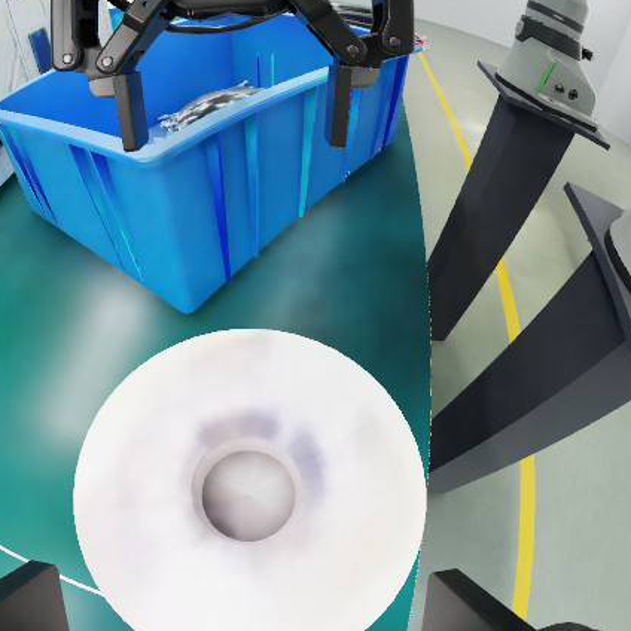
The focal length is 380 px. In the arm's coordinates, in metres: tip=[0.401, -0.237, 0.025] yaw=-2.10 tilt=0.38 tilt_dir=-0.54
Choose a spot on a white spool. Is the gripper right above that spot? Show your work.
White spool: at (177, 506)
Spot straight below the gripper: (250, 576)
Error right in the picture ≈ -0.032 m
Error up in the picture ≈ 0.029 m
Picture right, in the arm's axes = (cos(yaw), sin(yaw)) = (cos(-2.10), sin(-2.10)) = (-0.505, -0.863)
Picture up, in the arm's axes = (-sin(yaw), cos(yaw)) = (0.863, -0.505)
Move = error right × picture right + error up × picture up = -0.032 × (-0.505, -0.863) + 0.029 × (0.863, -0.505) = (0.041, 0.013) m
New position = tip + move = (0.401, -0.237) + (0.041, 0.013) = (0.442, -0.224) m
Length of the move = √(0.041² + 0.013²) = 0.043 m
Lined up (within 0.02 m)? 0.043 ≥ 0.02, so no
